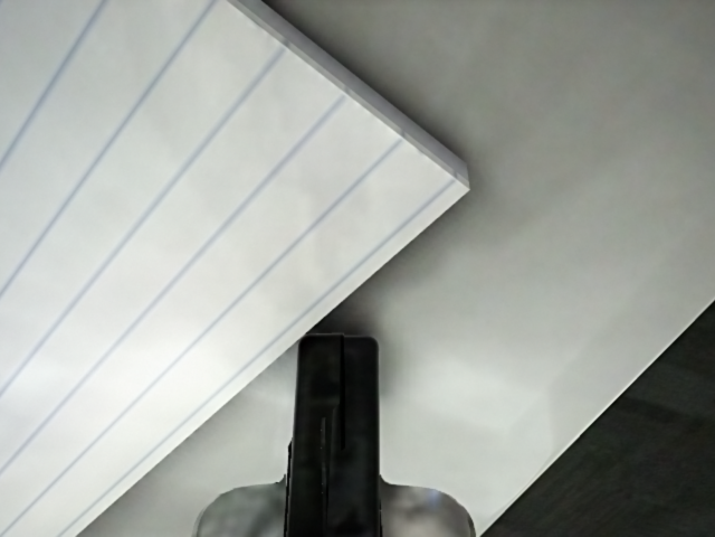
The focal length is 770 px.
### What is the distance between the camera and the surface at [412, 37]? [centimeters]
9.0 centimeters

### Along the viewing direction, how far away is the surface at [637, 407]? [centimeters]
175.7 centimeters

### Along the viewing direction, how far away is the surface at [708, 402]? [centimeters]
173.6 centimeters

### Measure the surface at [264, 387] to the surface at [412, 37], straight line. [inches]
2.6 inches

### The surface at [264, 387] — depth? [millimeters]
132 millimeters

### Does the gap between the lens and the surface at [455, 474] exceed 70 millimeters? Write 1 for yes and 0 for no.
1

